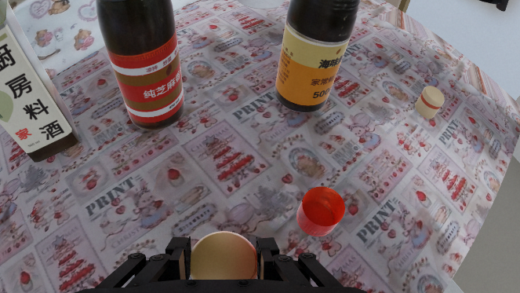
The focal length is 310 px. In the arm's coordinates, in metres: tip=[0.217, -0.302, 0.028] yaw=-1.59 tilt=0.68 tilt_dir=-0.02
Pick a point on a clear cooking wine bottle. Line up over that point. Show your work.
Clear cooking wine bottle: pixel (1, 55)
Spot straight below the gripper: (227, 285)
Error right in the image ≈ -0.176 m
Error up in the image ≈ 0.129 m
Image right, in the arm's axes = (cos(yaw), sin(yaw)) = (cos(-1.59), sin(-1.59)) = (-0.019, -1.000)
Image up, in the arm's axes = (-sin(yaw), cos(yaw)) = (1.000, -0.019)
Move = error right × image right + error up × image up = -0.176 × (-0.019, -1.000) + 0.129 × (1.000, -0.019) = (0.132, 0.174) m
Goal = tip + move = (0.217, -0.302) + (0.132, 0.174) = (0.349, -0.128) m
Distance to move = √(0.132² + 0.174²) = 0.218 m
Lined up to begin with (within 0.02 m)? 0.218 ≥ 0.02, so no
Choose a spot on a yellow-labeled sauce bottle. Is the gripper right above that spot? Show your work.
Yellow-labeled sauce bottle: pixel (316, 52)
Spot straight below the gripper: (227, 285)
Error right in the image ≈ 0.078 m
Error up in the image ≈ 0.175 m
Image right, in the arm's axes = (cos(yaw), sin(yaw)) = (cos(-1.59), sin(-1.59)) = (-0.019, -1.000)
Image up, in the arm's axes = (-sin(yaw), cos(yaw)) = (1.000, -0.019)
Move = error right × image right + error up × image up = 0.078 × (-0.019, -1.000) + 0.175 × (1.000, -0.019) = (0.174, -0.081) m
Goal = tip + move = (0.217, -0.302) + (0.174, -0.081) = (0.391, -0.383) m
Distance to move = √(0.174² + (-0.081)²) = 0.192 m
Lined up (within 0.02 m)? 0.192 ≥ 0.02, so no
